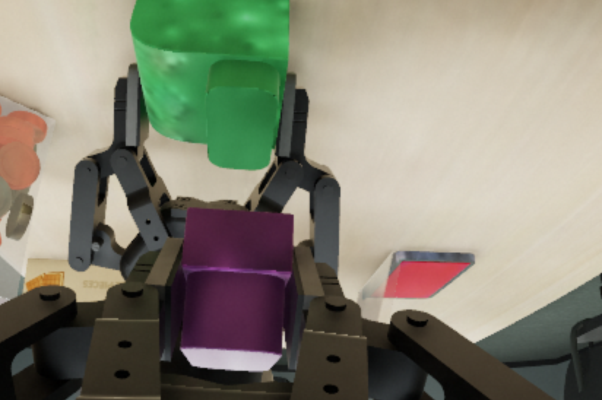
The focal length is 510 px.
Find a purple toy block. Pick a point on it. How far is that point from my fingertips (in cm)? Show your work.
Where the fingertips would meet: pixel (236, 279), depth ≈ 15.3 cm
Purple toy block: pixel (219, 251), depth ≈ 13.9 cm
Forward = object depth − fingertip depth = 13.9 − 15.3 = -1.4 cm
Right of the fingertips ≈ -0.5 cm
Down from the fingertips ≈ -1.0 cm
Straight-line distance = √(forward² + right² + down²) = √((-1.4)² + (-0.5)² + (-1.0)²) = 1.8 cm
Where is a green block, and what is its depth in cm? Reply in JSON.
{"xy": [211, 69], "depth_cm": 18.6}
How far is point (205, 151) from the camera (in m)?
0.316
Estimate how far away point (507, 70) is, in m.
0.228
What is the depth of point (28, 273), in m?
0.517
